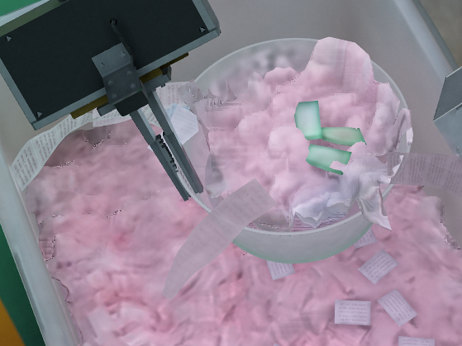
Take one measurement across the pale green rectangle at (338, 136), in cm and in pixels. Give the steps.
Actual span ~ 3.2 cm
Opposite edges: (322, 136), (362, 136)
Span in the image = 362 - 322 = 40 px
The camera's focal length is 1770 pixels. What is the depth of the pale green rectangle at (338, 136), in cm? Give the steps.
Distance from the camera = focal length * actual span / span in the image = 1770 * 3.2 / 40 = 141.6 cm
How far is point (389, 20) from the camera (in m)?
1.581
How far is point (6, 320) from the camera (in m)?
1.748
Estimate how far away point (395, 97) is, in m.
1.395
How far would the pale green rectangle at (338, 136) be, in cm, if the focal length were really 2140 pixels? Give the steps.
Distance from the camera = focal length * actual span / span in the image = 2140 * 3.2 / 40 = 171.2 cm
